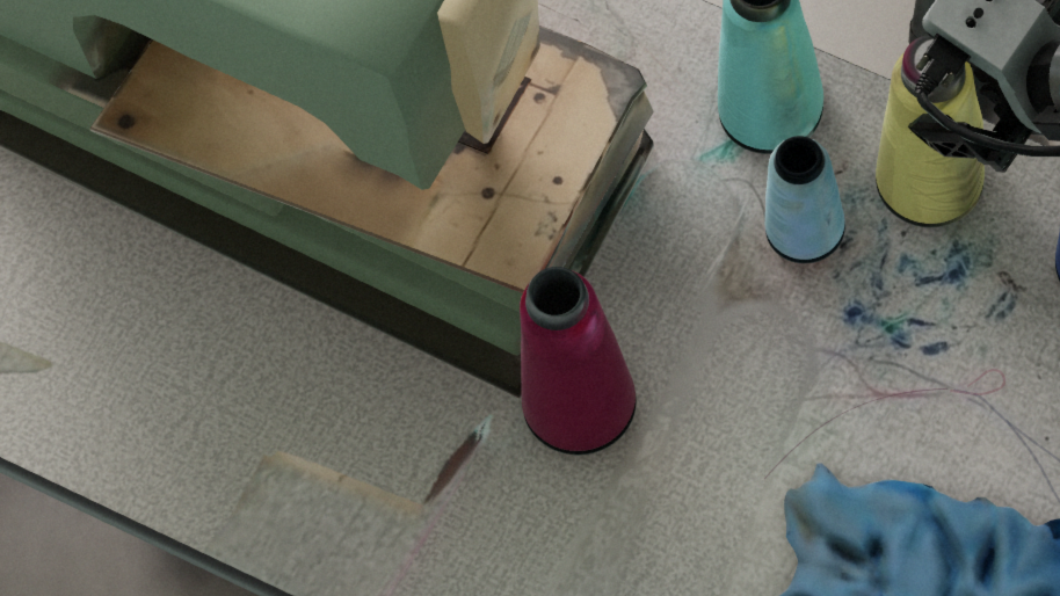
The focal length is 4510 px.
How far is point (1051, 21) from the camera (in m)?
2.633
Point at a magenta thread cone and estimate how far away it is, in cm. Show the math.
Pixel: (559, 402)
Edge pixels: (520, 363), (623, 358)
Size in the image = √((623 - 520)² + (363 - 358)²) = 103 px
Physical size ≈ 6.5 cm
Distance from the camera = focal length · physical size / size in the image = 4510 · 6.5 / 103 = 284.6 cm
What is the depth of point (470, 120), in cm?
269.3
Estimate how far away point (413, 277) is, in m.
2.813
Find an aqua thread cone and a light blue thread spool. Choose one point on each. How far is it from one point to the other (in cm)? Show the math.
Aqua thread cone: pixel (756, 2), depth ≈ 279.9 cm
Light blue thread spool: pixel (803, 160), depth ≈ 279.4 cm
Offset across the image ≈ 10.2 cm
Depth offset = 279.9 - 279.4 = 0.5 cm
Total distance = √(offset across the image² + depth offset²) = √(10.2² + 0.5²) = 10.2 cm
